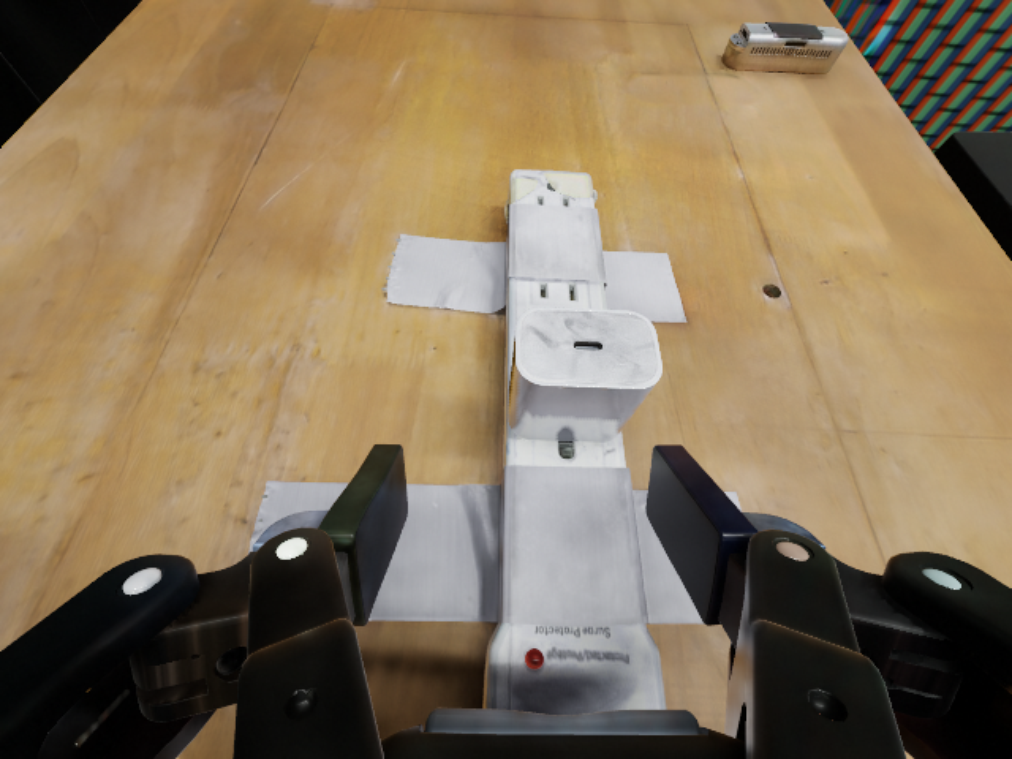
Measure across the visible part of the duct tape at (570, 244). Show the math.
Physical size ≈ 15.0 cm
Edge pixels: (392, 252), (670, 266)
Size in pixels = √((670 - 392)² + (266 - 252)²) = 278 px
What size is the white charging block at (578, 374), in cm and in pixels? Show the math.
Physical size ≈ 4.1 cm
Edge pixels: (511, 372), (659, 378)
Size in pixels = √((659 - 511)² + (378 - 372)²) = 148 px
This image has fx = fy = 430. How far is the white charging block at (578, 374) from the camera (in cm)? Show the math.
Depth = focal length · physical size / size in pixels = 430 · 4.1 / 148 = 11.9 cm
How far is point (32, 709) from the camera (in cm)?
4.6
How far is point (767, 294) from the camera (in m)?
0.237
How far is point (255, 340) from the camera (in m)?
0.202
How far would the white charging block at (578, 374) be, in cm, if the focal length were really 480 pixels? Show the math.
Depth = focal length · physical size / size in pixels = 480 · 4.1 / 148 = 13.3 cm
